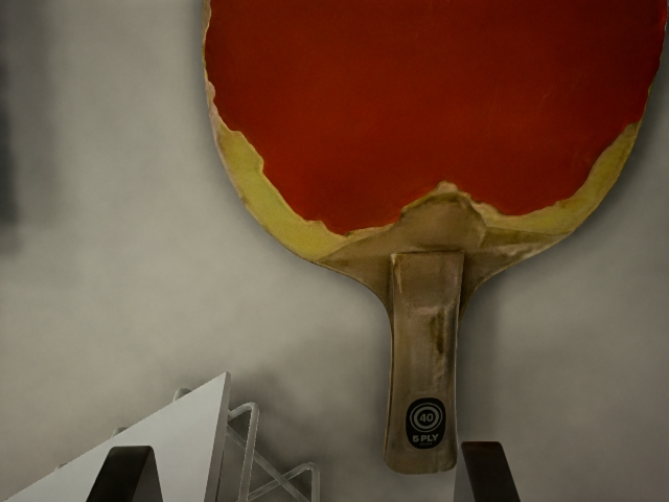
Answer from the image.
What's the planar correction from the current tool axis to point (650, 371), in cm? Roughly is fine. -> To center point (650, 371) on the tool axis, the gripper moves 15 cm right and 8 cm down.
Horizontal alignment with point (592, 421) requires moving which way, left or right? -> Right, as far as I can tell.
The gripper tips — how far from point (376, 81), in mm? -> Roughly 129 mm.
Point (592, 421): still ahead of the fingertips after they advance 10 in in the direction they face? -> no
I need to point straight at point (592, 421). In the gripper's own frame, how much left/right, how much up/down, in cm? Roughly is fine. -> It's 13 cm right and 11 cm down in the gripper's frame.
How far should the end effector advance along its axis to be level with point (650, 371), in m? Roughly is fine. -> About 0.14 m.
